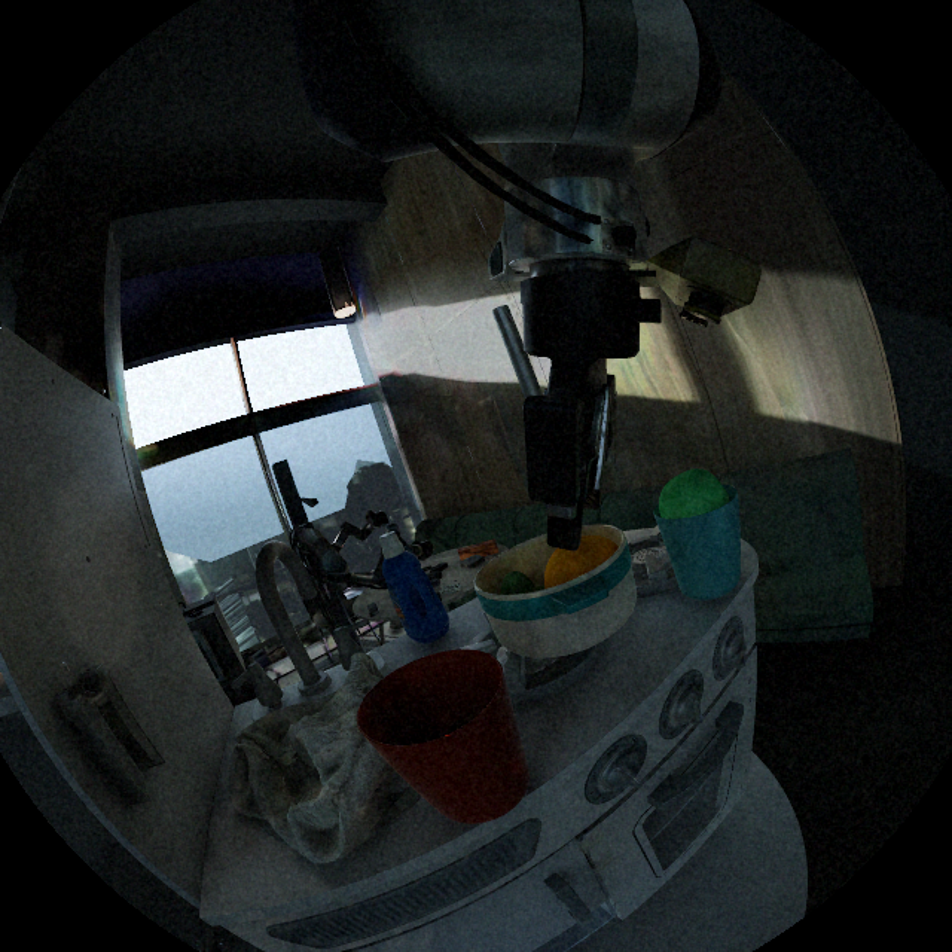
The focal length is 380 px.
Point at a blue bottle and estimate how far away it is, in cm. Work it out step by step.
Position in the image: (429, 618)
Edge pixels: (382, 535), (435, 641)
Size in pixels = sqrt((435 - 382)**2 + (641 - 535)**2) = 119 px
Real size ~ 12.9 cm
Depth = focal length * real size / size in pixels = 380 * 12.9 / 119 = 41.2 cm
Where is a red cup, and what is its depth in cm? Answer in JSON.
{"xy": [451, 763], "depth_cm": 12.6}
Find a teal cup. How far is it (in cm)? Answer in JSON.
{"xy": [707, 539], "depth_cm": 24.8}
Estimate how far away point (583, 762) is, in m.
0.173
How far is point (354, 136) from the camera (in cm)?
10.2
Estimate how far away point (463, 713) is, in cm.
19.5
